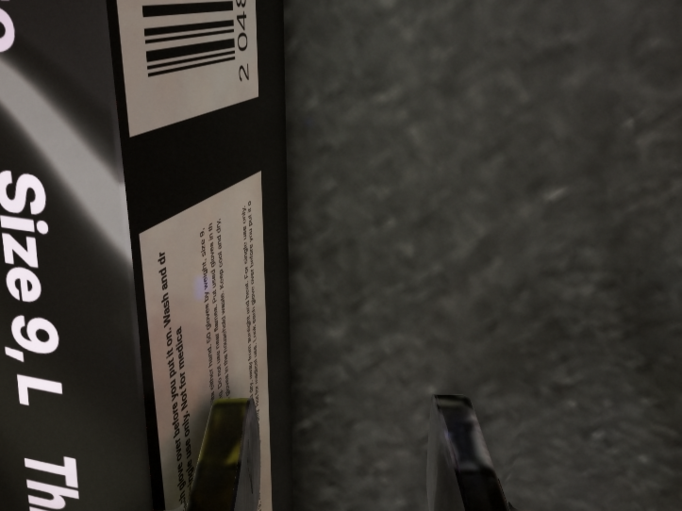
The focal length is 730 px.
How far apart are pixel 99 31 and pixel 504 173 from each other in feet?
0.250

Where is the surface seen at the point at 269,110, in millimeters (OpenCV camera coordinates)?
(-14, -28, 139)

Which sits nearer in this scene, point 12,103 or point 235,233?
point 12,103

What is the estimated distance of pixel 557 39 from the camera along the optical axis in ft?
0.408

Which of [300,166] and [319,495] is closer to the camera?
[300,166]

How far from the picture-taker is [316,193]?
0.151m

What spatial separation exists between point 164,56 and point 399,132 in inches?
2.02

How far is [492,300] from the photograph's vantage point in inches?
5.69

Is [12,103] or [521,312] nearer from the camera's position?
[12,103]

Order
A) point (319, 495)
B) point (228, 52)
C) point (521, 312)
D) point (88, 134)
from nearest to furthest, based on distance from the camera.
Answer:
point (88, 134), point (228, 52), point (521, 312), point (319, 495)

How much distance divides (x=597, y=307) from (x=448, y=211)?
0.110 ft

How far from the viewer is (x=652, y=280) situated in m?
0.134

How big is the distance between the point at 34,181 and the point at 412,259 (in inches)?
2.93

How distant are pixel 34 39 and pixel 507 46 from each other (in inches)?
3.05

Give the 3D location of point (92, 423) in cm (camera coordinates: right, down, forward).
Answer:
(-3.9, 2.7, 11.5)

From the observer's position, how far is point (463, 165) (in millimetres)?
138

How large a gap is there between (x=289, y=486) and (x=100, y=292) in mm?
89

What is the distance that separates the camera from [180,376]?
121mm

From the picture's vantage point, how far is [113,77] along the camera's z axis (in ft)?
0.310

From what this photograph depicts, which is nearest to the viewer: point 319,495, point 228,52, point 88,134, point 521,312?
point 88,134

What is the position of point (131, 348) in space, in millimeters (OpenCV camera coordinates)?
(-31, 14, 108)

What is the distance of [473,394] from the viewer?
0.503ft

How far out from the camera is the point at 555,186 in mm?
133
